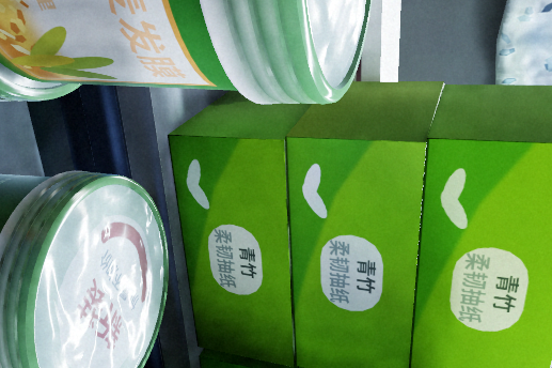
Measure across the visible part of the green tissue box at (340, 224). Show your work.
True size ≈ 8.2 cm
Edge pixels: (288, 218), (419, 234)
Size in the image = √((419 - 288)² + (234 - 218)²) = 132 px
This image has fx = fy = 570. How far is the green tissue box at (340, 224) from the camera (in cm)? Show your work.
Distance from the camera = focal length × true size / size in the image = 570 × 8.2 / 132 = 35.4 cm
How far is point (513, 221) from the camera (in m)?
0.33
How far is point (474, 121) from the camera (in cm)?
33.9
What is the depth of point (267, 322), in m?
0.43
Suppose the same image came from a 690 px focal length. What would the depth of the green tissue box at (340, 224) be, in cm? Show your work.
Distance from the camera = focal length × true size / size in the image = 690 × 8.2 / 132 = 42.9 cm
